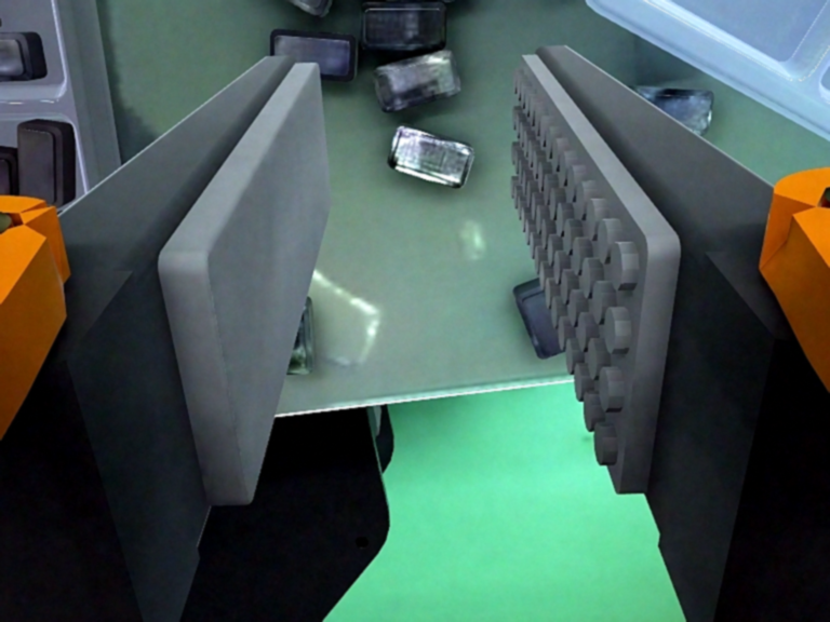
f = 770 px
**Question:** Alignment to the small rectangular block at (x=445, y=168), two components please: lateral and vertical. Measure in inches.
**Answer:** 0.4in right / 2.0in down

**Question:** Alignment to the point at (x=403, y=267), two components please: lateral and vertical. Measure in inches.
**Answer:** 0.2in left / 3.6in down

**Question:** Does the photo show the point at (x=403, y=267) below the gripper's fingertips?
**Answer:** yes

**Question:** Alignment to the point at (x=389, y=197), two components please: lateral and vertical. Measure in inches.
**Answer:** 0.4in left / 2.5in down

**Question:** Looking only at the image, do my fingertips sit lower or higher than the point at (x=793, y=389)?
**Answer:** higher

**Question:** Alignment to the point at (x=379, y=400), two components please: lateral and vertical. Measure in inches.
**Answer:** 0.5in left / 5.7in down

